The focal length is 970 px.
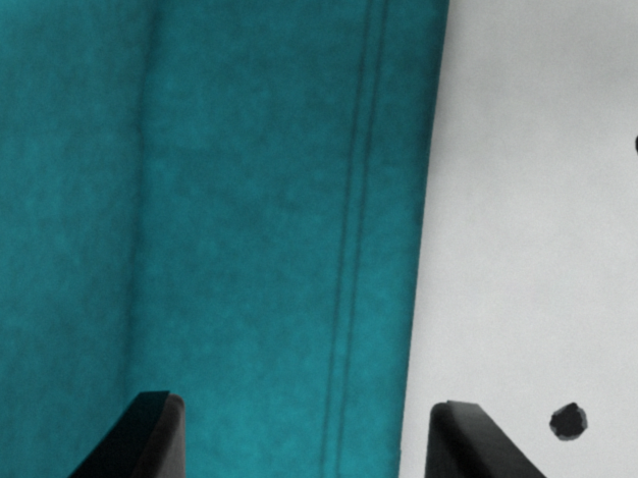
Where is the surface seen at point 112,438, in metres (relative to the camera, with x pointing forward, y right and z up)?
(0.105, -0.022, -0.022)

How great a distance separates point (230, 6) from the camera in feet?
0.717

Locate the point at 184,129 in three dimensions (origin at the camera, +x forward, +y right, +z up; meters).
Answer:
(0.221, -0.031, 0.025)

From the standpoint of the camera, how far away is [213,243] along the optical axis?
22.5cm

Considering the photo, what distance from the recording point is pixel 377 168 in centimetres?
22.7

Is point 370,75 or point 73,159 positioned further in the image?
point 370,75

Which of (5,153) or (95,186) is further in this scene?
(95,186)

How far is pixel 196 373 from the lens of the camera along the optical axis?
22.8 cm

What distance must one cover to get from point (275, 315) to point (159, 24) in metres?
0.072

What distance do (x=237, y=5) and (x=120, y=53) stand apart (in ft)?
0.096

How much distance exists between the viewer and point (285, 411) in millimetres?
231

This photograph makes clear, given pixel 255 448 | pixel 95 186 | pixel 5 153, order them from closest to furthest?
pixel 5 153 < pixel 95 186 < pixel 255 448

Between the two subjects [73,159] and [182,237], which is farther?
[182,237]

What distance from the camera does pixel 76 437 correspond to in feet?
0.709

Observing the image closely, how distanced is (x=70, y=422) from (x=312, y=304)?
61mm

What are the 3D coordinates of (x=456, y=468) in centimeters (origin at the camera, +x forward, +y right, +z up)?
(10.6, 1.5, -2.5)

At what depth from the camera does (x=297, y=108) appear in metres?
0.223

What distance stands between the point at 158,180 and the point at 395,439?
8.3 centimetres

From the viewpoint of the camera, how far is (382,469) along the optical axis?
23.5 centimetres

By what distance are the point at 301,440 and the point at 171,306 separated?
0.146ft

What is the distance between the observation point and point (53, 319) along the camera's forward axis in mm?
205

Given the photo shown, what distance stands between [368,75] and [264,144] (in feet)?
0.094

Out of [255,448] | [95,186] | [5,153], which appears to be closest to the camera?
[5,153]
